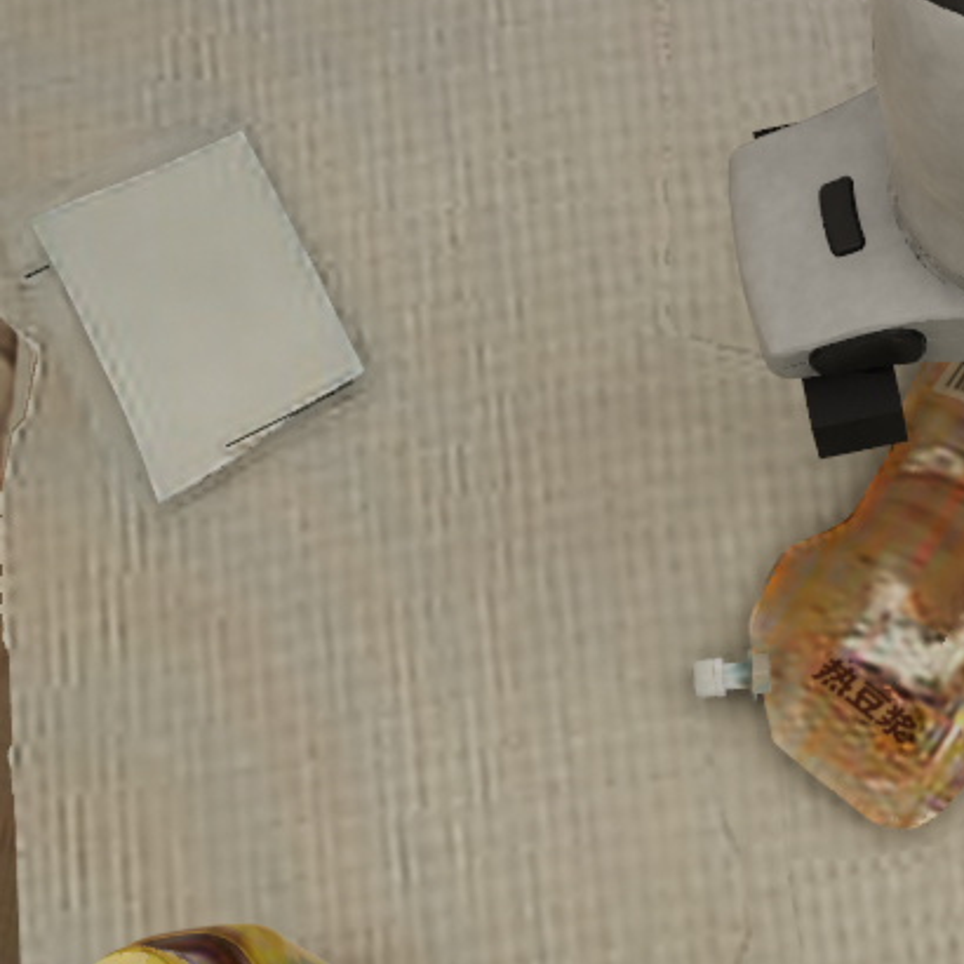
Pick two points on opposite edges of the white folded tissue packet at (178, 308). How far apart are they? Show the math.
Physical size ≈ 10.7 cm
Endpoints: (59, 360), (306, 254)
Size in pixels = √((306 − 59)² + (360 − 254)²) = 269 px
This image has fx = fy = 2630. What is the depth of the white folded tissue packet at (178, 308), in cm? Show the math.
Depth = focal length × physical size / size in pixels = 2630 × 10.7 / 269 = 104.6 cm
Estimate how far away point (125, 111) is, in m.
1.08
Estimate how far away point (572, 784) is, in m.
0.96
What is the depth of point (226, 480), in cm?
101.9
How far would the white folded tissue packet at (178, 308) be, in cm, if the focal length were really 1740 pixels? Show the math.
Depth = focal length × physical size / size in pixels = 1740 × 10.7 / 269 = 69.2 cm
